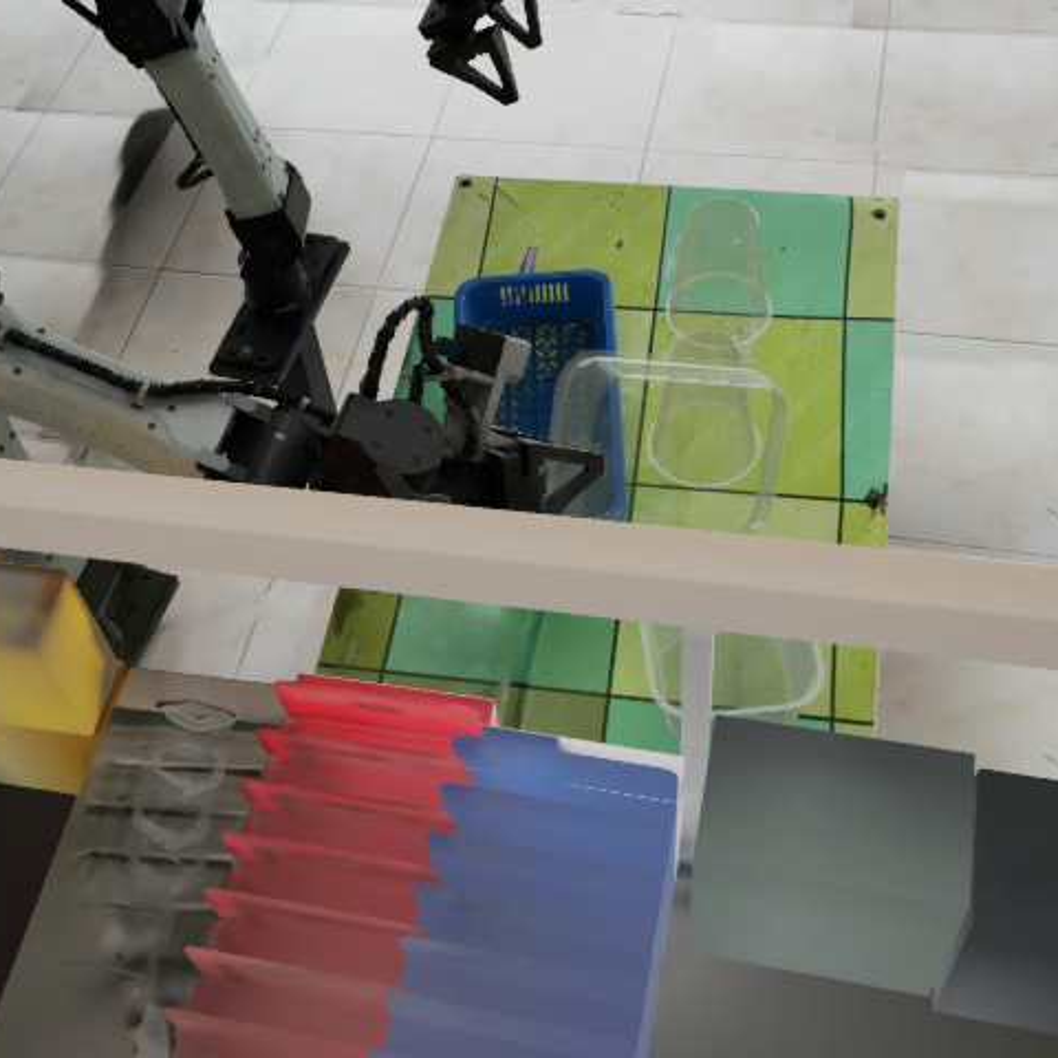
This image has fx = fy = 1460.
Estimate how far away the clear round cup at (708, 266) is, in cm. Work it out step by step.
Actual span ≈ 8.6 cm
Edges: (677, 262), (764, 275)
Span in pixels = √((764 - 677)² + (275 - 262)²) = 88 px
Depth = focal length × actual span / span in pixels = 1460 × 8.6 / 88 = 142.7 cm
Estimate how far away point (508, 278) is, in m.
1.492
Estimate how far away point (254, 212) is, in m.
1.428
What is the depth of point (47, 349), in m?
0.938
